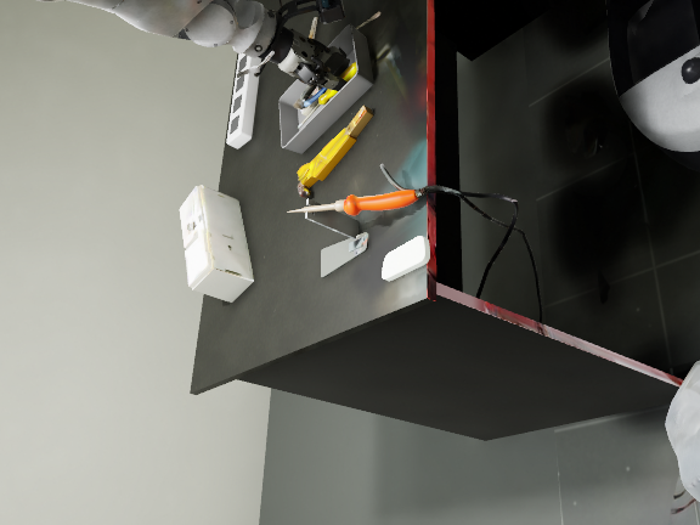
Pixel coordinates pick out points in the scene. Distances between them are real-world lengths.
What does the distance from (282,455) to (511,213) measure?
3.695 feet

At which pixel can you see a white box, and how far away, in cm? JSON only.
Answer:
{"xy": [216, 212], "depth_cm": 141.1}

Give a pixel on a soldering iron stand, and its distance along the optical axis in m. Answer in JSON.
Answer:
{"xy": [325, 218], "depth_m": 1.088}

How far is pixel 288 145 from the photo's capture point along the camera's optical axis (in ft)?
4.30

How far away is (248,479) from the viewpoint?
2.52 m

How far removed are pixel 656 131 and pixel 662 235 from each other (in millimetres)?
357

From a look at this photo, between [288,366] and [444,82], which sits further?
[444,82]

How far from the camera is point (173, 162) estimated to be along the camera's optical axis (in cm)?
274.0

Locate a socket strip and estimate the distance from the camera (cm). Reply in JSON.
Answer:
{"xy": [238, 123], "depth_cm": 152.9}

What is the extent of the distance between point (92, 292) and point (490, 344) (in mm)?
1557

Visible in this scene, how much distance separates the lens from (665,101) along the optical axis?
1317mm

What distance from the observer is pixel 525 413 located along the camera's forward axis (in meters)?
1.60

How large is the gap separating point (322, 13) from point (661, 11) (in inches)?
31.68

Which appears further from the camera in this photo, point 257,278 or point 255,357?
point 257,278

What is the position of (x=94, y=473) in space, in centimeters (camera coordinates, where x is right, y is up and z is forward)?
(-73.7, -60.8, 221.3)

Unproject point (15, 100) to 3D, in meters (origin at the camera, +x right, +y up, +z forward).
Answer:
(-1.054, 0.511, 2.429)

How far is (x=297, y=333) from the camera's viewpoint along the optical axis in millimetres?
1170

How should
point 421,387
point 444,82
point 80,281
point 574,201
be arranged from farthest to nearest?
1. point 80,281
2. point 444,82
3. point 574,201
4. point 421,387

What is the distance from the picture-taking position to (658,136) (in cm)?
136.0

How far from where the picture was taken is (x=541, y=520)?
164.9 cm
